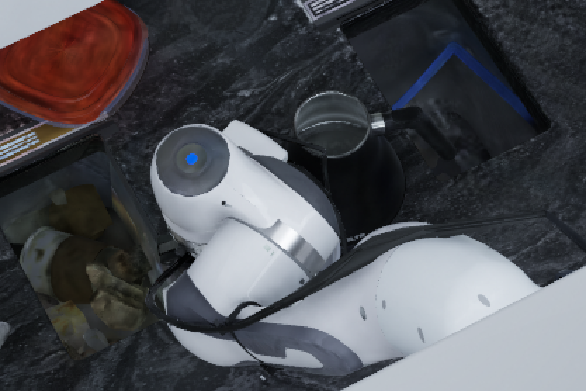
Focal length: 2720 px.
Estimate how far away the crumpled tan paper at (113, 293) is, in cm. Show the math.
Actual size ≈ 5.2 cm
Edges: (100, 319), (122, 278)
Size in the image = √((122 − 100)² + (319 − 278)²) = 47 px
Depth = focal length × actual size / size in the image = 2720 × 5.2 / 47 = 300.9 cm
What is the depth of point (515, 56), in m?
3.040
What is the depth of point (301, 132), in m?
2.956
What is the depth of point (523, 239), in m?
2.918
